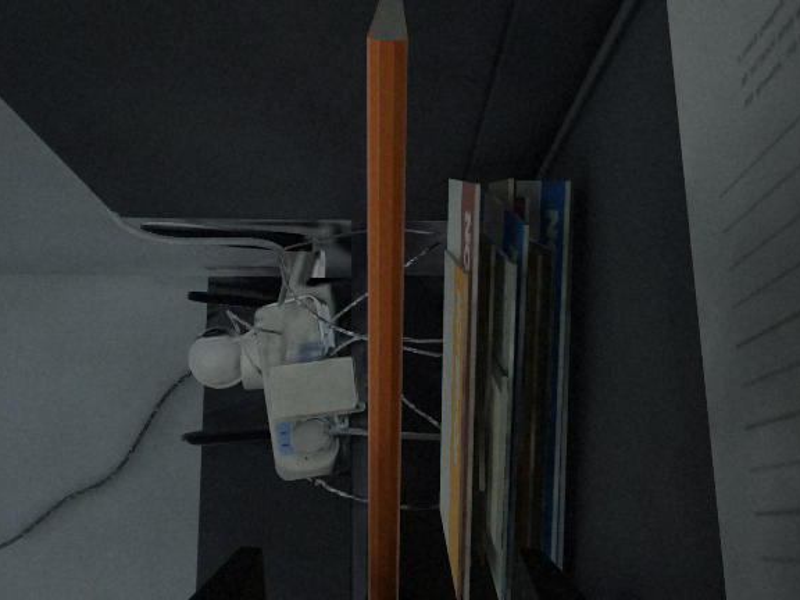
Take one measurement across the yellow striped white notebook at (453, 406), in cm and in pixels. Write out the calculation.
Actual size: about 19.6 cm
Opposite edges: (449, 559), (457, 259)
Size in the image = sqrt((457 - 449)^2 + (559 - 259)^2) = 300 px
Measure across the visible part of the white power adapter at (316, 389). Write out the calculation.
Actual size: about 5.2 cm
Opposite edges: (313, 361), (320, 416)
Size in the image = sqrt((320 - 313)^2 + (416 - 361)^2) = 55 px
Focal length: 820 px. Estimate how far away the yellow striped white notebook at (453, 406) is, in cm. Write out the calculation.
Depth = focal length * actual size / size in the image = 820 * 19.6 / 300 = 53.6 cm
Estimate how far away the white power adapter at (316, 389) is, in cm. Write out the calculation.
Depth = focal length * actual size / size in the image = 820 * 5.2 / 55 = 77.5 cm
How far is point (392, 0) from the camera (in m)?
0.131
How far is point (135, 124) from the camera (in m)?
0.546
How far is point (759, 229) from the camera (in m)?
0.211
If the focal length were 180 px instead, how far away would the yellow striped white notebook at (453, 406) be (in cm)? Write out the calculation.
Depth = focal length * actual size / size in the image = 180 * 19.6 / 300 = 11.8 cm
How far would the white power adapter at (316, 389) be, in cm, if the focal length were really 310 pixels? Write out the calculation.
Depth = focal length * actual size / size in the image = 310 * 5.2 / 55 = 29.3 cm
